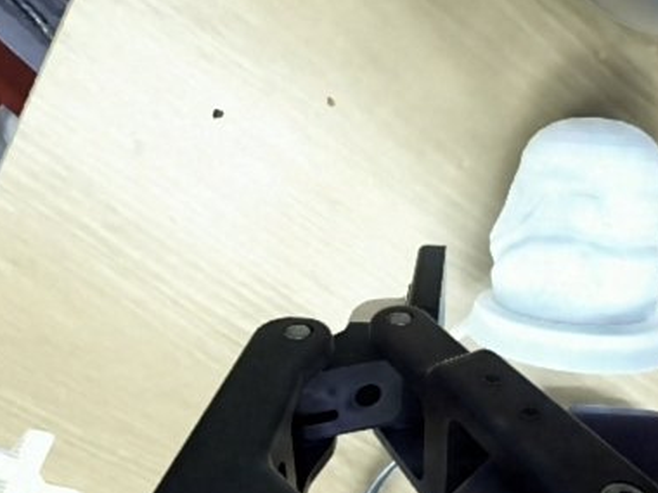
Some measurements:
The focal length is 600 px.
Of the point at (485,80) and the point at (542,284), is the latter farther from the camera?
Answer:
no
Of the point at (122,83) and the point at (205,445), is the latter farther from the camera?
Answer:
no
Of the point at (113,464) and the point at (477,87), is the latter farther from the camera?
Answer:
no
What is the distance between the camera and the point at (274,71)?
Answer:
22.8 cm
